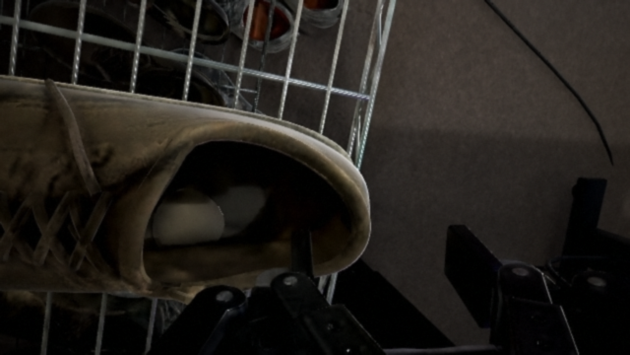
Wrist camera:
1. Where along the depth axis is the wire shoe rack at pixel column 123, row 45, counting from the camera? In millimeters, please. Tell me briefly.
Somewhere near 238 millimeters.
2. Where along the depth axis is the spot at pixel column 569, row 29, counting from the camera? In millimeters, please. Tell me briefly.
Somewhere near 1045 millimeters.
3. Where along the depth axis is the spot at pixel column 164, row 116, counting from the camera? In millimeters, please. Tell me briefly.
Somewhere near 184 millimeters.
4. Where along the depth axis is the spot at pixel column 104, row 165, counting from the camera? In millimeters, please. Tell me briefly.
Somewhere near 165 millimeters.
